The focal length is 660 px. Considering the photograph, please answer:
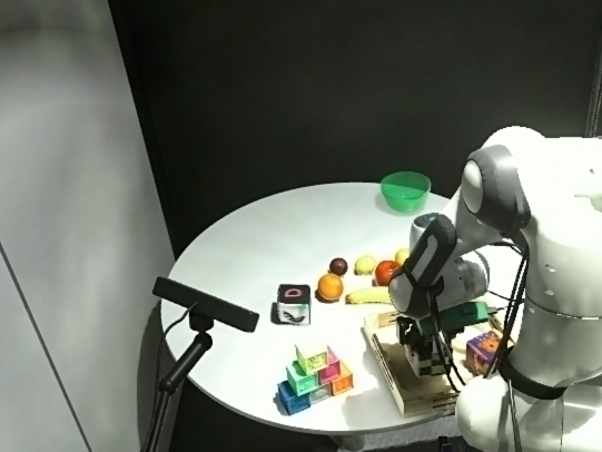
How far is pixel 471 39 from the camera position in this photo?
2114mm

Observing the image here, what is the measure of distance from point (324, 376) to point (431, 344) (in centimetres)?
24.0

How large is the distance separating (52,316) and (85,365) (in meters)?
0.220

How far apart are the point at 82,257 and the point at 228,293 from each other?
42.5cm

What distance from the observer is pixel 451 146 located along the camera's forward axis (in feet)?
7.665

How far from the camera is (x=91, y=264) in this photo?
1691 millimetres

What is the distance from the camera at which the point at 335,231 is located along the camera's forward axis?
2.044 metres

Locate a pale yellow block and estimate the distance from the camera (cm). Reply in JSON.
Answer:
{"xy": [309, 361], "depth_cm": 143.6}

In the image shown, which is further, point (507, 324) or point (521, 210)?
point (507, 324)

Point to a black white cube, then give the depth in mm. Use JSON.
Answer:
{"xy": [287, 298], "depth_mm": 1693}

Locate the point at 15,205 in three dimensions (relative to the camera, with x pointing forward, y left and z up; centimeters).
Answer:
(130.4, 58.6, 4.2)

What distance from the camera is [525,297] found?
0.881 metres

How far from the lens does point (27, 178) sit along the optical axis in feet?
4.468

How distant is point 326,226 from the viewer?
206.6cm

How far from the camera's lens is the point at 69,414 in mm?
1513

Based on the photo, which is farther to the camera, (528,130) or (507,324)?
(528,130)

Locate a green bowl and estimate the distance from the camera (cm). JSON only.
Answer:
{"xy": [414, 193], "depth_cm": 213.2}

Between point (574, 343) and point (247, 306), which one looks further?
point (247, 306)

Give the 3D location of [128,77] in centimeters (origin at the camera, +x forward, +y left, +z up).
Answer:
(208.0, 55.5, 47.8)

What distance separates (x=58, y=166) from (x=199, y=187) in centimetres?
98.4
